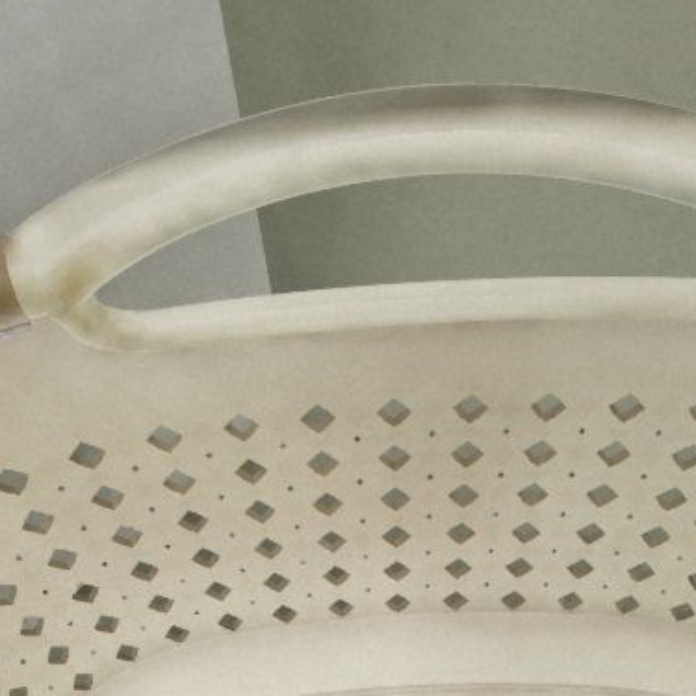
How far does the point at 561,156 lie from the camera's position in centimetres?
19.1

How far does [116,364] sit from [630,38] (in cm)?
34.2

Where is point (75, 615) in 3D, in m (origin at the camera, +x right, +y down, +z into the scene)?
(-0.055, 0.053, 0.283)

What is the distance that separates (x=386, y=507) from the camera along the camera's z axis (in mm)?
271

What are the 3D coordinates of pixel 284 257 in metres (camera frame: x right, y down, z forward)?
(-0.021, -0.030, 0.478)

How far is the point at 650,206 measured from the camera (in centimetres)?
48.1

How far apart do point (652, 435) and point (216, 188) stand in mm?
95

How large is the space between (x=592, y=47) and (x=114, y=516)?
31.2 centimetres

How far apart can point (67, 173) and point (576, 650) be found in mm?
150

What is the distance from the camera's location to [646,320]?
214 mm

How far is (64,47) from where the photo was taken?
0.773 ft

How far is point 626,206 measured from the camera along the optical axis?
48.2 centimetres

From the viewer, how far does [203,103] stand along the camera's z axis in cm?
27.7

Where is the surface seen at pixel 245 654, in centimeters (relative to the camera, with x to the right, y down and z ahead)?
(-2.3, 6.8, 31.5)

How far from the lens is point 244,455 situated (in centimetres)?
24.8

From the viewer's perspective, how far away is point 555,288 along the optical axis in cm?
20.8

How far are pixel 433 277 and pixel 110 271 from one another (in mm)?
284
